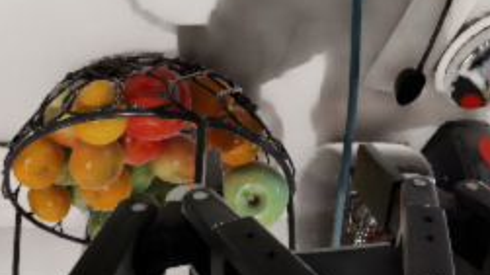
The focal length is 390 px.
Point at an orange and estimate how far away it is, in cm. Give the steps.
Position in the image: (104, 170)
Edge pixels: (68, 164), (122, 164)
Size in pixels = 122 - 68 = 54 px
Actual size ≈ 4.9 cm
Distance = focal length · actual size / size in pixels = 390 · 4.9 / 54 = 35.4 cm
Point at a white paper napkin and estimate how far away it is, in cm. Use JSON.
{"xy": [381, 77], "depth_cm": 41.7}
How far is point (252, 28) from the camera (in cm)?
36.0
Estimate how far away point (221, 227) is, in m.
0.10
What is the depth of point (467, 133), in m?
0.47
